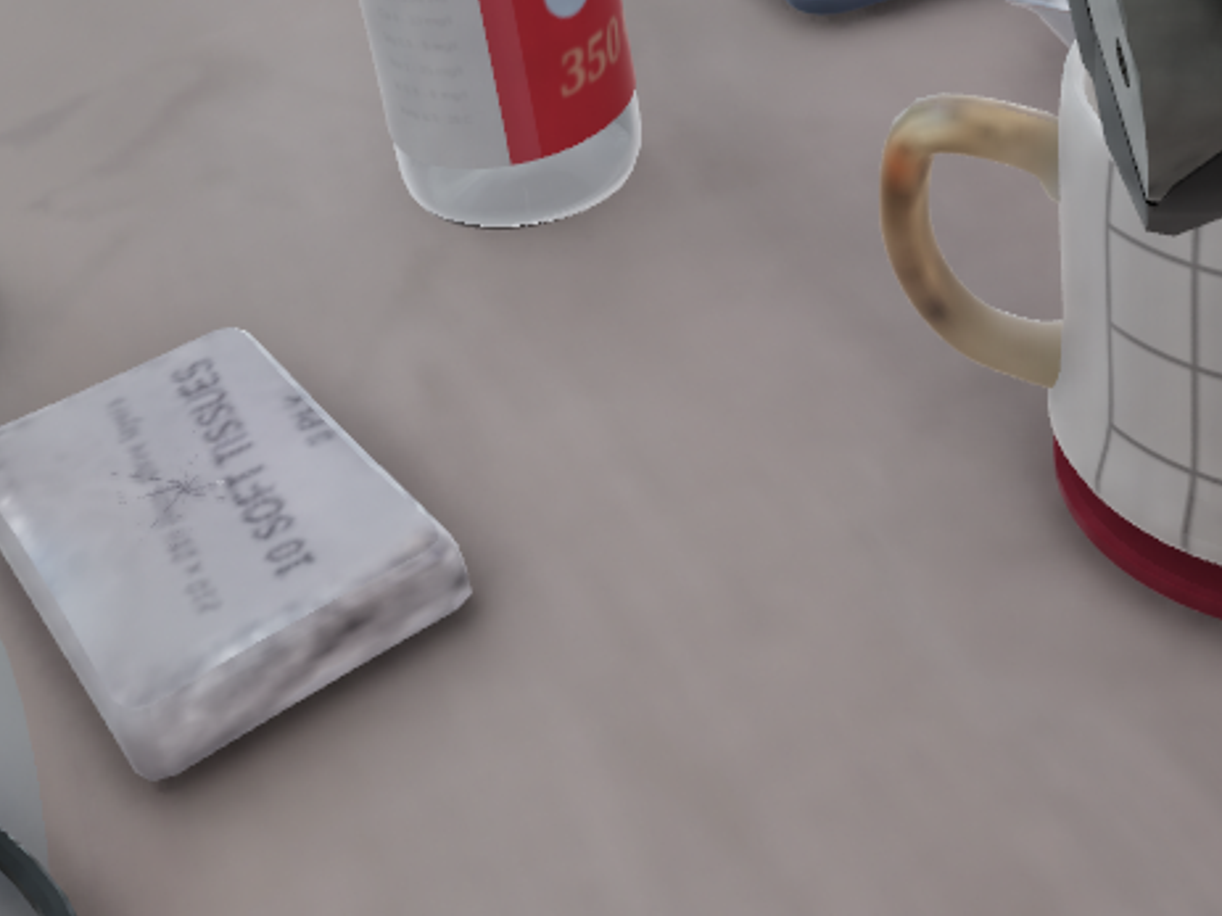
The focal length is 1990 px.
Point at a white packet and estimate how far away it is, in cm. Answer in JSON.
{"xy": [143, 513], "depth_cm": 36.1}
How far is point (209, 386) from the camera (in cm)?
39.3
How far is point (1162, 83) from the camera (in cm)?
18.8
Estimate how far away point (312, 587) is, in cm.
34.1
